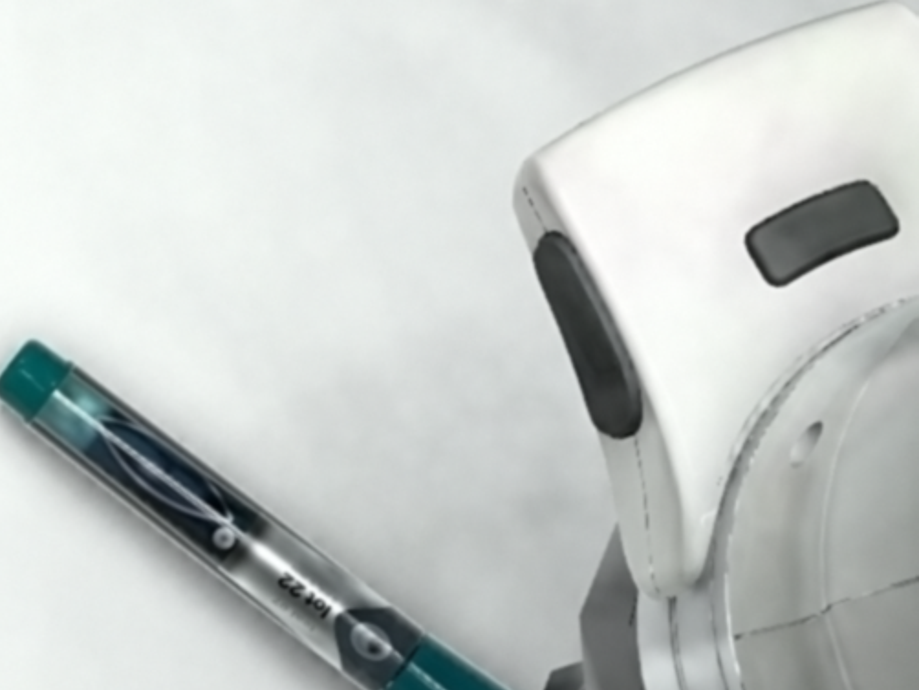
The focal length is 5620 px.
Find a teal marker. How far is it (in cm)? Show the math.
Location: (167, 498)
Endpoints: (9, 360), (402, 666)
Apparent size = √((402 - 9)² + (666 - 360)²) = 498 px
Physical size ≈ 9.6 cm
Depth = focal length × physical size / apparent size = 5620 × 9.6 / 498 = 108.3 cm
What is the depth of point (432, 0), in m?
1.119
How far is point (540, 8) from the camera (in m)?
1.123
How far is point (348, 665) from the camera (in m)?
1.085
